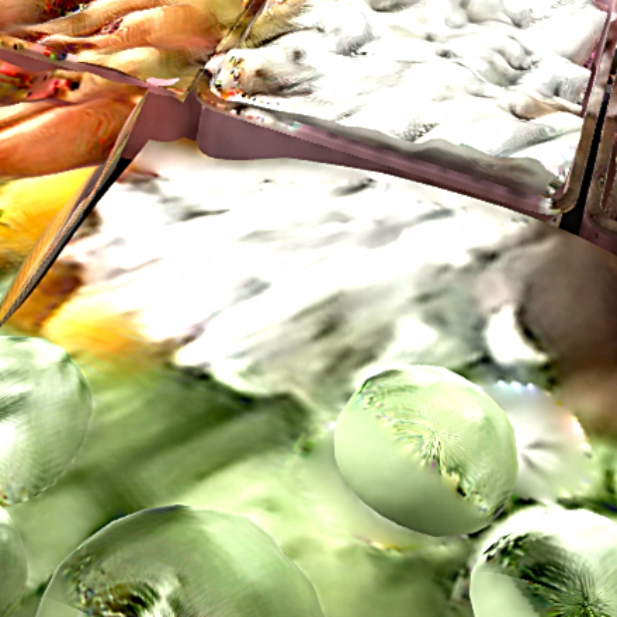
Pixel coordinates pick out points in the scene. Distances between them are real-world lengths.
The estimated distance from the spot at (18, 10) to the spot at (159, 27) is 13.4 cm.
In this image, the depth of the spot at (159, 27) is roughly 105.0 cm.
The estimated depth of the spot at (270, 125) from the camera is 99.9 cm.
Along the camera's viewing axis, the spot at (18, 10) is 109.8 cm out.
The Euclidean distance from the spot at (156, 14) to the spot at (166, 117) measures 8.7 cm.
